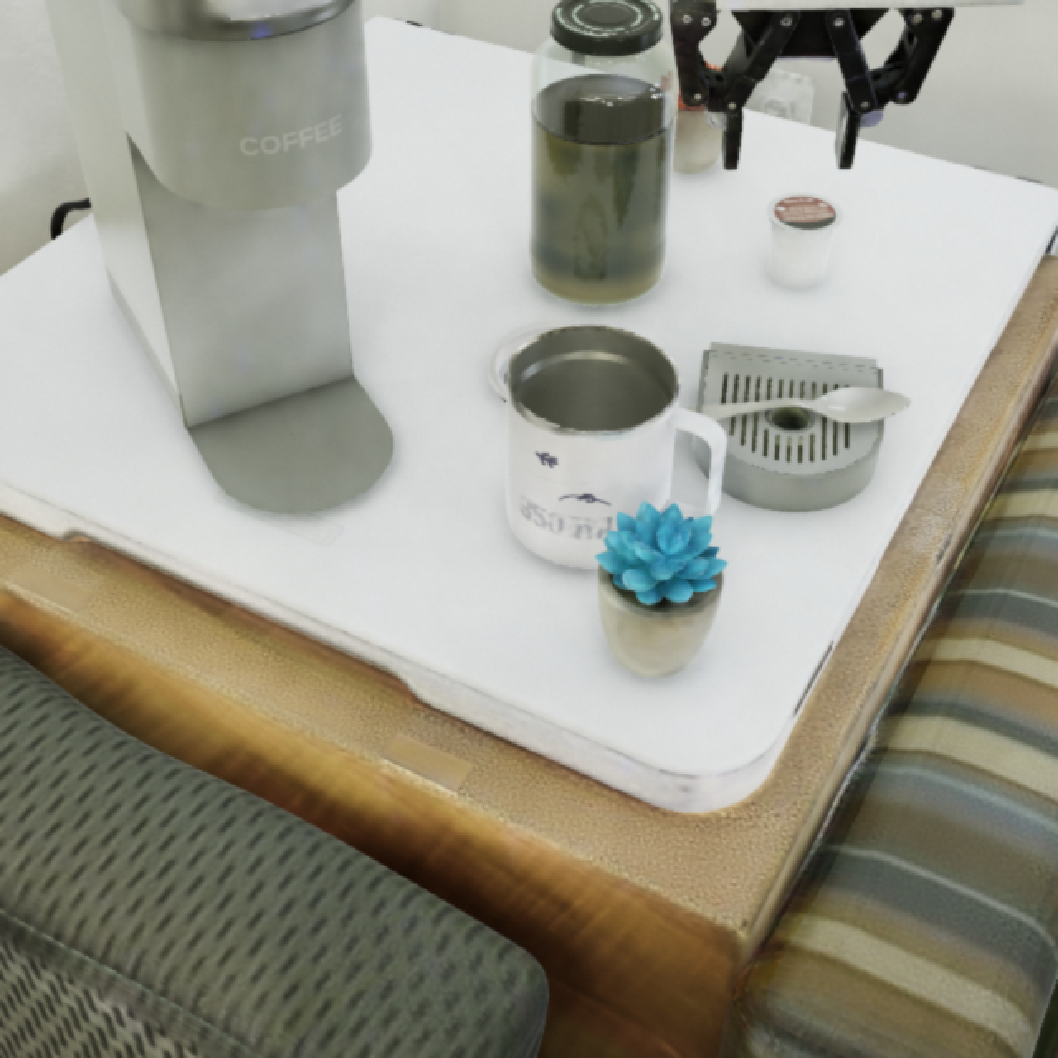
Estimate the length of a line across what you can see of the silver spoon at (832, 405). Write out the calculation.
True size ≈ 10.3 cm
Opposite edges: (726, 405), (908, 405)
Size in pixels = 908 - 726 = 182 px
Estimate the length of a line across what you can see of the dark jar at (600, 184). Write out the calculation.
True size ≈ 16.1 cm
Opposite edges: (597, 305), (604, 56)
Size in pixels = sqrt((604 - 597)^2 + (305 - 56)^2) = 249 px
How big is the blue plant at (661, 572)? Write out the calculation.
True size ≈ 8.1 cm
Opposite edges: (661, 512), (661, 677)
Size in pixels = 677 - 512 = 165 px
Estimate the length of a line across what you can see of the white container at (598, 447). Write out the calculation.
True size ≈ 11.3 cm
Opposite edges: (505, 447), (725, 447)
Size in pixels = 725 - 505 = 220 px
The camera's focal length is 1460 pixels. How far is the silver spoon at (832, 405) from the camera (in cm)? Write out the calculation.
Distance from the camera = focal length * true size / size in pixels = 1460 * 10.3 / 182 = 82.6 cm
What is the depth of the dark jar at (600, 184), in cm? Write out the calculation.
Distance from the camera = focal length * true size / size in pixels = 1460 * 16.1 / 249 = 94.4 cm
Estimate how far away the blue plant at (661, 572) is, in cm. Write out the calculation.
Distance from the camera = focal length * true size / size in pixels = 1460 * 8.1 / 165 = 71.7 cm
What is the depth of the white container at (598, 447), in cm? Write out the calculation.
Distance from the camera = focal length * true size / size in pixels = 1460 * 11.3 / 220 = 75.0 cm
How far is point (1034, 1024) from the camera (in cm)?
67.2
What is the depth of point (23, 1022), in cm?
76.9
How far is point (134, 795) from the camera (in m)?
0.737
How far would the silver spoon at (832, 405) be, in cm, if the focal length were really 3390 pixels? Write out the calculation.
Distance from the camera = focal length * true size / size in pixels = 3390 * 10.3 / 182 = 191.9 cm
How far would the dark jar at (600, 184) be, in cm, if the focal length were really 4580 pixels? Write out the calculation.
Distance from the camera = focal length * true size / size in pixels = 4580 * 16.1 / 249 = 296.1 cm
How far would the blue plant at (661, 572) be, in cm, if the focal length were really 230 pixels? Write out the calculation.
Distance from the camera = focal length * true size / size in pixels = 230 * 8.1 / 165 = 11.3 cm
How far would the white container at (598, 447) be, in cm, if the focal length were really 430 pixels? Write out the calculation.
Distance from the camera = focal length * true size / size in pixels = 430 * 11.3 / 220 = 22.1 cm
